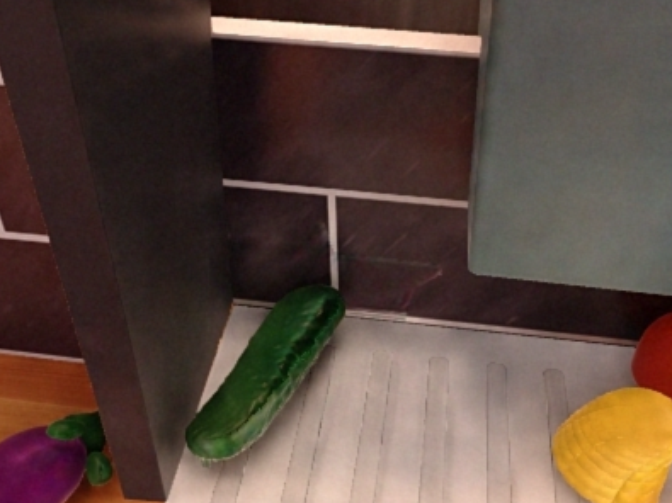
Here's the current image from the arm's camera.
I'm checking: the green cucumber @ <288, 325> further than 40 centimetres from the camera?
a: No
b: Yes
a
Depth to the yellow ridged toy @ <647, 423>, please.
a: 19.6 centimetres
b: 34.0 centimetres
a
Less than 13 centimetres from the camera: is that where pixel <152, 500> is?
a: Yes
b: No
b
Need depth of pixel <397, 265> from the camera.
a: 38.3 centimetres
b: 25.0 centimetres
b
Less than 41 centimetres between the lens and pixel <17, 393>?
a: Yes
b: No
a
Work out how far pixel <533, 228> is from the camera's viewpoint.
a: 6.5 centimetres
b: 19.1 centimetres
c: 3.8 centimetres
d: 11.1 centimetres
b
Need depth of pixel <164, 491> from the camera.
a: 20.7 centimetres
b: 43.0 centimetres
a
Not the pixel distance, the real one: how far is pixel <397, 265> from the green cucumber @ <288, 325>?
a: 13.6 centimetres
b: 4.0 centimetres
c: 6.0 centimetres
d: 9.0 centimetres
b
